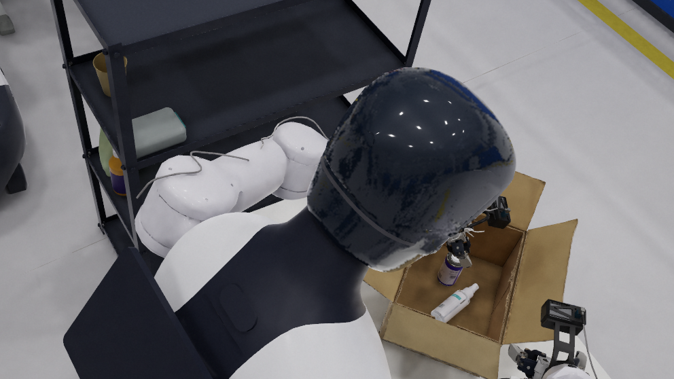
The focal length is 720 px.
What is the distance between the camera and the white spray bottle near (452, 310)?

1.60 m

The surface at (598, 131) — depth?

2.95 m

Please tell me the depth of the surface at (52, 3) as seen from the camera.

1.62 m

How far away from the viewer does the blue spray can near (443, 277) sit?

1.66 m

